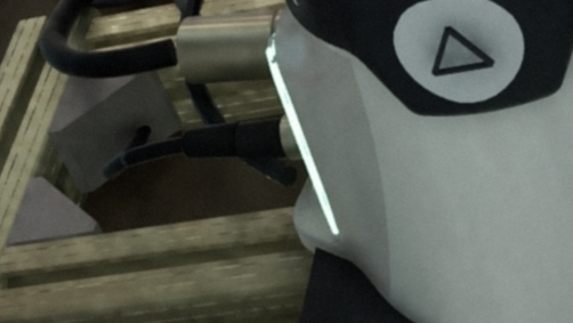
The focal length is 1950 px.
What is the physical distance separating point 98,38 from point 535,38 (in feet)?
1.055

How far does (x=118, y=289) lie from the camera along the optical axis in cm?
66.4

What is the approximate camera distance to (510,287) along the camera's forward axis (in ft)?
1.805

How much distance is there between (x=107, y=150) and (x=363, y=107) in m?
0.238

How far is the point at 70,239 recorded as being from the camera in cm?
69.4

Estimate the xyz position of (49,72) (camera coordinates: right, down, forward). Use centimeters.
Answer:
(-9.5, -3.6, 77.9)

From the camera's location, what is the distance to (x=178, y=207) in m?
0.749

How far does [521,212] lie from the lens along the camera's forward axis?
0.535 metres

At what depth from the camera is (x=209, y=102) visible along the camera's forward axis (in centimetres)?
67.5

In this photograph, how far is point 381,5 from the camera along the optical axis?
0.498m

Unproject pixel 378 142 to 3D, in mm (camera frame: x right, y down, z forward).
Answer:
(26, -5, 547)

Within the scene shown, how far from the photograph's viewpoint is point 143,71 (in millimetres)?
683

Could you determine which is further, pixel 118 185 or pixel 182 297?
pixel 118 185

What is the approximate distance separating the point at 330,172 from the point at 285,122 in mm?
49

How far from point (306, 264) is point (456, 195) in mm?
112

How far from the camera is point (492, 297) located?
1.820ft

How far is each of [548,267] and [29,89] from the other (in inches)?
12.24

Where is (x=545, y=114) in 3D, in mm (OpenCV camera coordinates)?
(68, -12, 515)

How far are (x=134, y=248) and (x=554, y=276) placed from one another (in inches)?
7.26
